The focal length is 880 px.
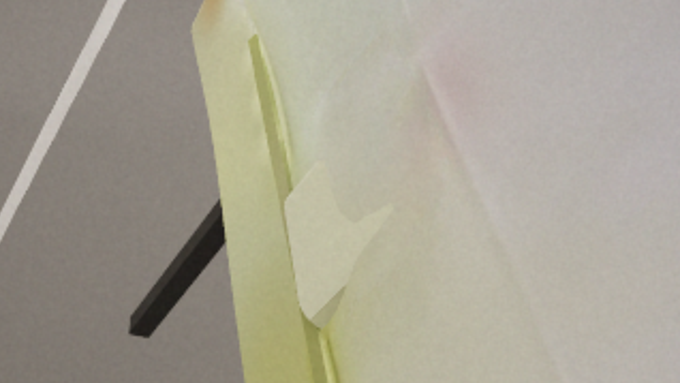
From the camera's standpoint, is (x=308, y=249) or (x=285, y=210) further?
(x=285, y=210)

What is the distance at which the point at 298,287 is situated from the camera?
693 millimetres

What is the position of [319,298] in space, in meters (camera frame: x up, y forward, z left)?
(-0.080, 0.668, 0.015)

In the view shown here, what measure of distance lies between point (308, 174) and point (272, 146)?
9.3 cm

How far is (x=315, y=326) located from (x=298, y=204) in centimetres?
10.0

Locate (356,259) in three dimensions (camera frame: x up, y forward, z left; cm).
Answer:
(-4.9, 63.5, -1.2)

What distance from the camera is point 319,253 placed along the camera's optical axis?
675mm

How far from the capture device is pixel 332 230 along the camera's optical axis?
665 millimetres

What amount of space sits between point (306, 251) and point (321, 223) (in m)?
0.028

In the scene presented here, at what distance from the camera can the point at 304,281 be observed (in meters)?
0.686

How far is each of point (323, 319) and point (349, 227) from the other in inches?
3.15

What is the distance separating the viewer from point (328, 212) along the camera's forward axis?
2.217ft

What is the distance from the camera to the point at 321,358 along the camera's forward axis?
674 millimetres

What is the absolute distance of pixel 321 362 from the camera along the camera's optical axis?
673 millimetres

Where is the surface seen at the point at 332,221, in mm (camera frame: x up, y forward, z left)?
(-23, 668, 6)

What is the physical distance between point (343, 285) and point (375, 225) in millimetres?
60

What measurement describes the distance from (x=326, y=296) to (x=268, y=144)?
0.195m

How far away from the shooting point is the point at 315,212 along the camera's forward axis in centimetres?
69.3

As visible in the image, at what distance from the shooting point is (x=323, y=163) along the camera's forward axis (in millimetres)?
697
